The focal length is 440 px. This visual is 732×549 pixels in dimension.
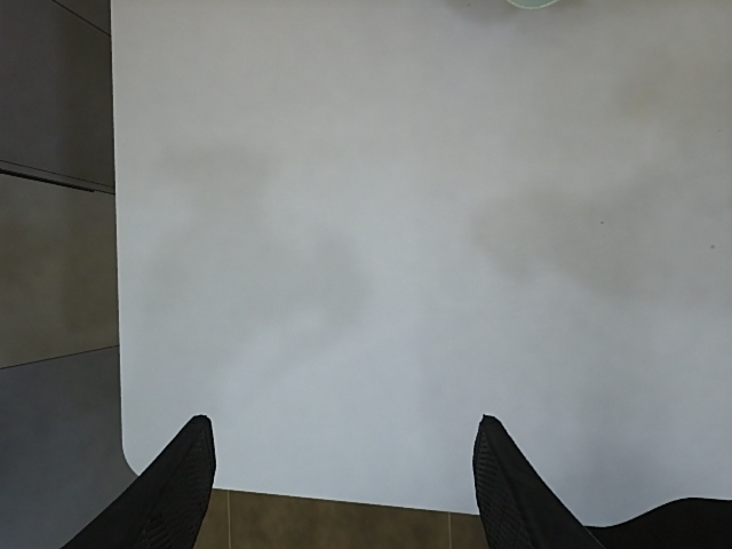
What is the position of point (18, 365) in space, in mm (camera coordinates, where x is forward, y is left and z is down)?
(816, 645, 169)

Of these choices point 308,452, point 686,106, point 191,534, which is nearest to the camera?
point 191,534

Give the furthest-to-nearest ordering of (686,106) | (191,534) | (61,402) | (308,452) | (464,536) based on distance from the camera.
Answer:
1. (464,536)
2. (61,402)
3. (308,452)
4. (686,106)
5. (191,534)

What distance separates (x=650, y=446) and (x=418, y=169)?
243 millimetres

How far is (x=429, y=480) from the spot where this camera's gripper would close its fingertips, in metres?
0.220

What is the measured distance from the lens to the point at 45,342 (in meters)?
0.860

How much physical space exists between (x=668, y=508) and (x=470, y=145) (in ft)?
2.570

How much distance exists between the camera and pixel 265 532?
3.865 ft

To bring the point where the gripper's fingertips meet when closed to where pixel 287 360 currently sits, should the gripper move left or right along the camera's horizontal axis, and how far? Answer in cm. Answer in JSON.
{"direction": "left", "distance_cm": 5.6}

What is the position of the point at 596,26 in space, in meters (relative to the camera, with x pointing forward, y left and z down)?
(0.296, -0.155, -0.167)

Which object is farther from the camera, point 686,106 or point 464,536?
point 464,536

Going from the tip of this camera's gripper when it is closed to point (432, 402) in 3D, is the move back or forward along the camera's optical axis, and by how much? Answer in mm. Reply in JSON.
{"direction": "forward", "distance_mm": 188}

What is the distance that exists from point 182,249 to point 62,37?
2.670 feet

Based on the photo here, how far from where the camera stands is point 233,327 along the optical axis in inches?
14.47

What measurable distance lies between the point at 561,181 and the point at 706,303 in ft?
0.388

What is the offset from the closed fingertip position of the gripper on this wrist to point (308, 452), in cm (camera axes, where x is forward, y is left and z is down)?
(21.3, 3.9, 9.1)

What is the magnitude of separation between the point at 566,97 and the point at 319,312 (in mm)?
235

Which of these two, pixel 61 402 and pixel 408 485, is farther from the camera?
pixel 61 402

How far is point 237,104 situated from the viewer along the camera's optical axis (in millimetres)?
368

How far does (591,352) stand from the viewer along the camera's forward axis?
29.6 centimetres

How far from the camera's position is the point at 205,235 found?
376mm

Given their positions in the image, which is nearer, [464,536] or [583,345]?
[583,345]

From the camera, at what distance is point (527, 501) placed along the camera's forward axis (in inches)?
3.90

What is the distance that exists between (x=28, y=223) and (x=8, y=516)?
55.0cm

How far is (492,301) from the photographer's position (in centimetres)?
31.3

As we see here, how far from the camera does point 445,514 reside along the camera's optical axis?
1.053 m

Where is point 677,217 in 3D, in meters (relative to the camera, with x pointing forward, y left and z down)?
(0.283, -0.201, -0.036)
